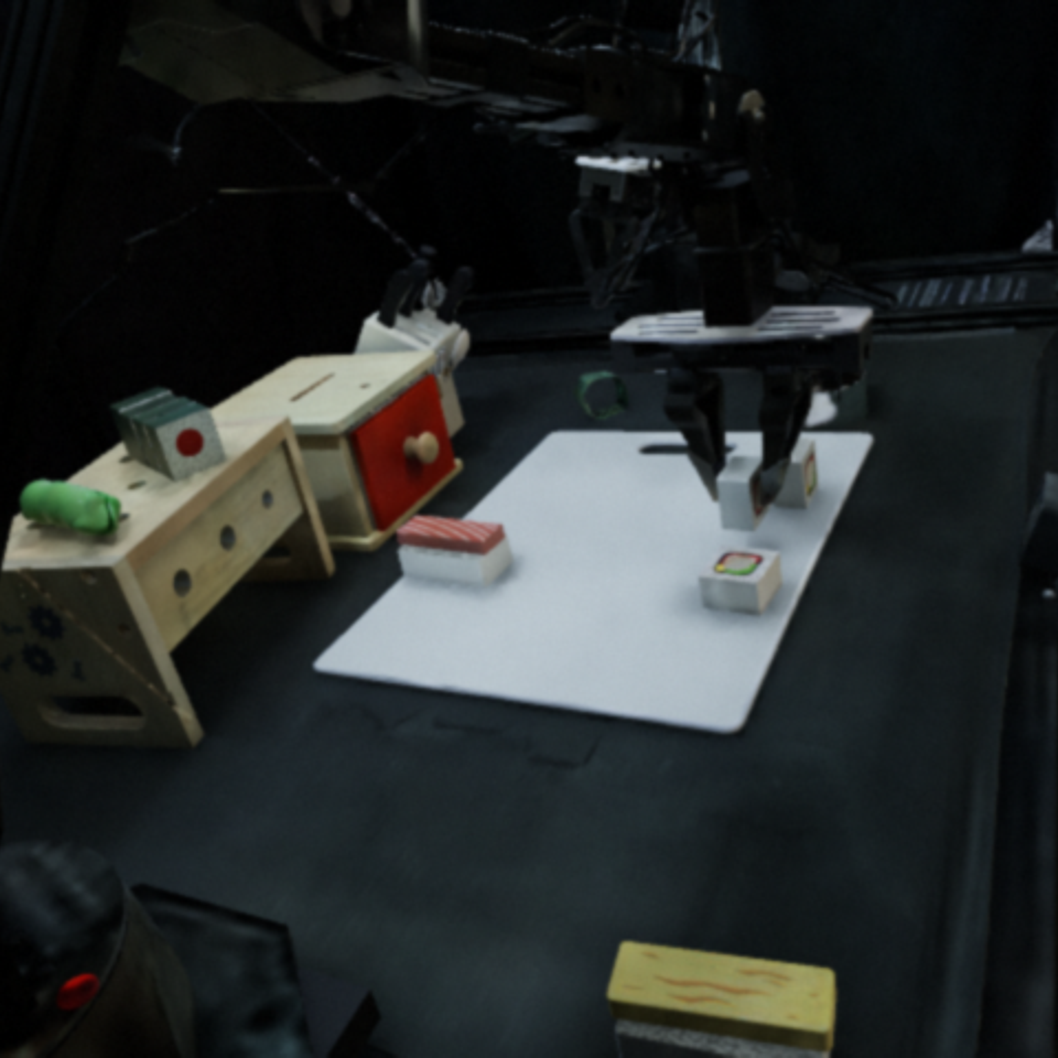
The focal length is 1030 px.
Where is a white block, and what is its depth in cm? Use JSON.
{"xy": [743, 501], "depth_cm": 63.8}
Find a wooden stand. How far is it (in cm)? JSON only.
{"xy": [69, 618], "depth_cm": 58.1}
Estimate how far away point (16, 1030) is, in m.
0.311
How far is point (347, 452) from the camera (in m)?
0.768
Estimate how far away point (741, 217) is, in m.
0.578
